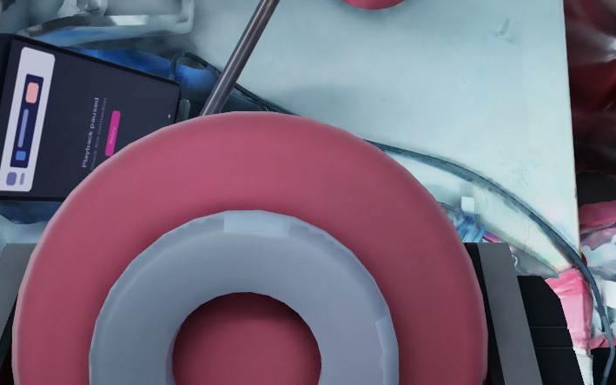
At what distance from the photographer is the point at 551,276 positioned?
25.22 inches

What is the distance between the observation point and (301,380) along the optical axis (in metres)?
0.11

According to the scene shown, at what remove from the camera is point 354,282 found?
106mm

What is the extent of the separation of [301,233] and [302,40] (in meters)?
0.56

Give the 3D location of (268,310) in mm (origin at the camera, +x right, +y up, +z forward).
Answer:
(-5, -15, 112)

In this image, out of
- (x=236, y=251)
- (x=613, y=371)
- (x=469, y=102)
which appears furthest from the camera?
(x=613, y=371)

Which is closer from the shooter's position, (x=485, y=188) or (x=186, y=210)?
(x=186, y=210)

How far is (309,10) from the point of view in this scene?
0.65 metres

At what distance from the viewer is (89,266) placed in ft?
0.37

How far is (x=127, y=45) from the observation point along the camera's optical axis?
0.66m

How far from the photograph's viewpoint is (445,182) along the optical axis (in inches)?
25.49

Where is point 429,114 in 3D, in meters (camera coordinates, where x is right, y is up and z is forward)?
(0.089, 0.057, 0.646)

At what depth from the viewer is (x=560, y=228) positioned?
643 millimetres

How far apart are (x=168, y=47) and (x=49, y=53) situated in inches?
9.12

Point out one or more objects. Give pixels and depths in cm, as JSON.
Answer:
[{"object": "dark cable", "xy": [566, 248], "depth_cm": 63.9}]

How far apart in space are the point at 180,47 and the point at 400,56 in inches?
6.40

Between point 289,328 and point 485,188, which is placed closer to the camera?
point 289,328

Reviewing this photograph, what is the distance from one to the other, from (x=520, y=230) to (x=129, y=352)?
56.8cm
